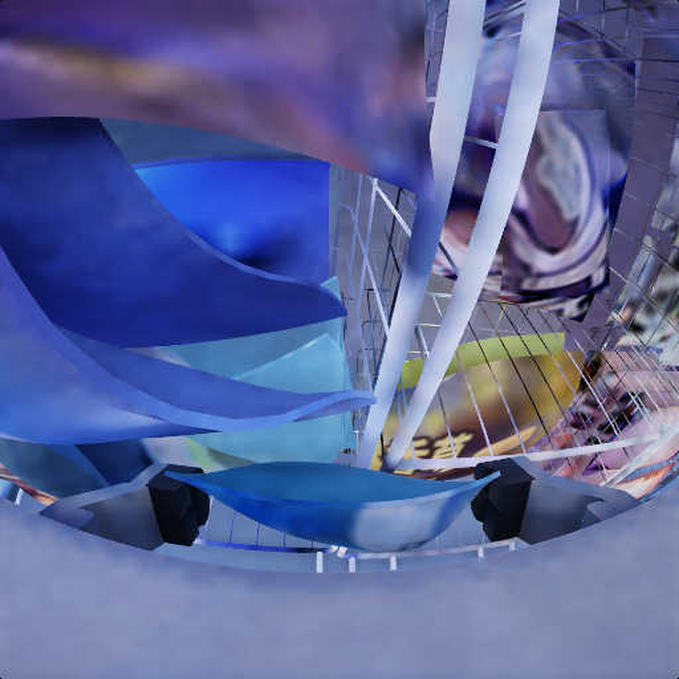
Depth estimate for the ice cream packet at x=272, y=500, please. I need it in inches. Estimated at 2.4 in.
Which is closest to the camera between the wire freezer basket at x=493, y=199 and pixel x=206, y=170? The wire freezer basket at x=493, y=199.
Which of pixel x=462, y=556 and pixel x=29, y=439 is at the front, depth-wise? The nearer one is pixel x=29, y=439.
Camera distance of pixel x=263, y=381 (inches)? The depth is 2.8 in.
